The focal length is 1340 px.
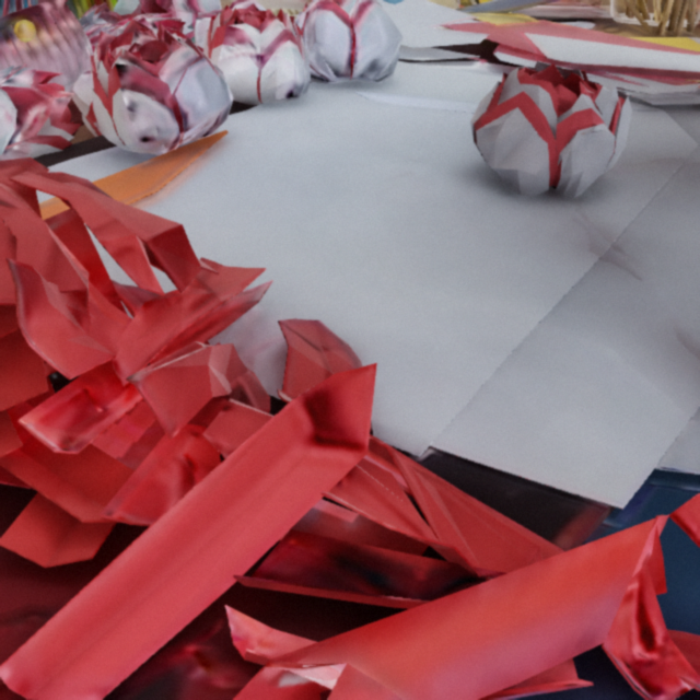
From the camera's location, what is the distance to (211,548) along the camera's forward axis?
26.3 cm

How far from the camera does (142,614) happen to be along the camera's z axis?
0.25 m

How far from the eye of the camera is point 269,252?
0.44 metres

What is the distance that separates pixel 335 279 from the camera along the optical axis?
0.42 metres

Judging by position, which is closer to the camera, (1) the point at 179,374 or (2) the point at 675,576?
(1) the point at 179,374

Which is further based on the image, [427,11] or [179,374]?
[427,11]

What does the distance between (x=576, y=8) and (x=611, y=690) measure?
835 mm

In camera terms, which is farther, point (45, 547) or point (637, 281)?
point (637, 281)

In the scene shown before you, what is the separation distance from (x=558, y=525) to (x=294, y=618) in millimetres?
72

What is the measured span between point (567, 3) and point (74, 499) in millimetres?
819

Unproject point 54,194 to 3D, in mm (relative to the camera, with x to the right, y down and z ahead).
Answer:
(-76, -40, 347)

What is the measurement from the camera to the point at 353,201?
49.0 cm

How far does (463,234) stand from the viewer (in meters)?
0.47

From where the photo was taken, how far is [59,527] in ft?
0.94

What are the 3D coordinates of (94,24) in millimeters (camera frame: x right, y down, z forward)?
(-132, -168, 696)

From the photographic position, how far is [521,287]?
42.8cm

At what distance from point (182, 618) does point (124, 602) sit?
0.01 metres
